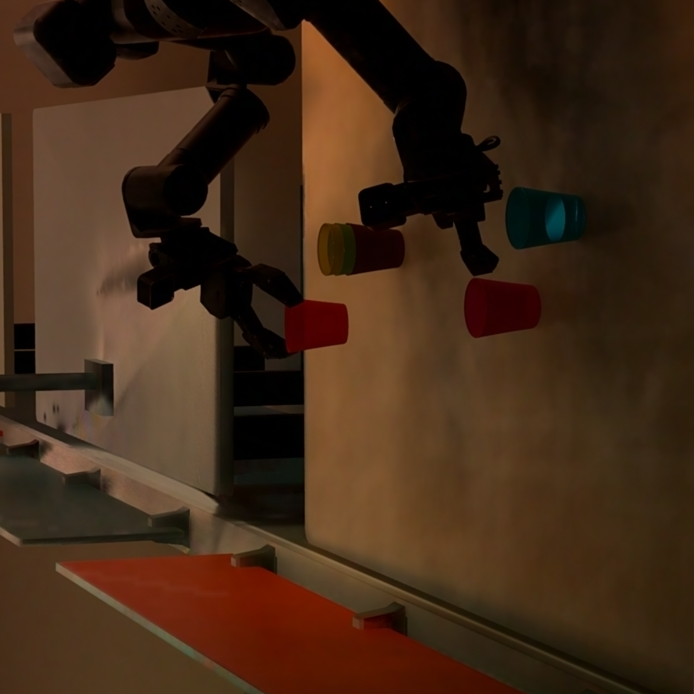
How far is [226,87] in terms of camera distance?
3798mm

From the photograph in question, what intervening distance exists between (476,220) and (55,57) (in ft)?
2.076

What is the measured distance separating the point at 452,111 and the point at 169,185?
91.4cm

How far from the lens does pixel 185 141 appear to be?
3740mm

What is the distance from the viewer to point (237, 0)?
9.400 ft

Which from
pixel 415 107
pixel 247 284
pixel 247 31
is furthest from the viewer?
pixel 247 284

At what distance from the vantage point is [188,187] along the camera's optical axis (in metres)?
3.689

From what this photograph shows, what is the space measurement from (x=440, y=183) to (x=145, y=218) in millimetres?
937

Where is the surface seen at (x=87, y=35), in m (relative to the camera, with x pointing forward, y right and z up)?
(3.295, -0.338, 0.406)

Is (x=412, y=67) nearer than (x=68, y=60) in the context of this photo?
Yes

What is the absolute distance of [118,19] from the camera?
3.320 m

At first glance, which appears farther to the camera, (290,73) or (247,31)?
(290,73)

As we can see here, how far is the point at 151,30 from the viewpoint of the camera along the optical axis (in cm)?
327.7

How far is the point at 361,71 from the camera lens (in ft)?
9.430

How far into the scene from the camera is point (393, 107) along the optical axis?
2.890m

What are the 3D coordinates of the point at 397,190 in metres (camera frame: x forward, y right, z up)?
(3.022, 0.061, 0.187)

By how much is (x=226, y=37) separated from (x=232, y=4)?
1.406ft

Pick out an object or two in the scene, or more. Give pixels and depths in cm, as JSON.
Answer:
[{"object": "teal plastic cup", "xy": [561, 222], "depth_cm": 317.2}]
